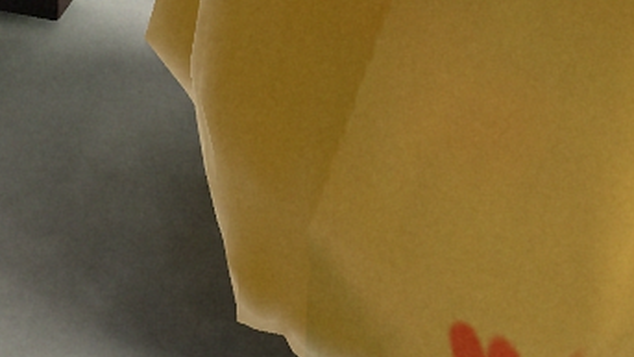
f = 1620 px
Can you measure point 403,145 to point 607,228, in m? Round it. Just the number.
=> 0.05
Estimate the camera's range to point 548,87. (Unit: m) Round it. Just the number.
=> 0.33
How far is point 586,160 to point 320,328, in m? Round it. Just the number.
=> 0.11
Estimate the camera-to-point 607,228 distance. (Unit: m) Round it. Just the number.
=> 0.33
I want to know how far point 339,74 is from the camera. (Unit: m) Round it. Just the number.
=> 0.36
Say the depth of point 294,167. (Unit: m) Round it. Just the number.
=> 0.38
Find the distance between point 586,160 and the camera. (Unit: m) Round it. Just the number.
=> 0.33
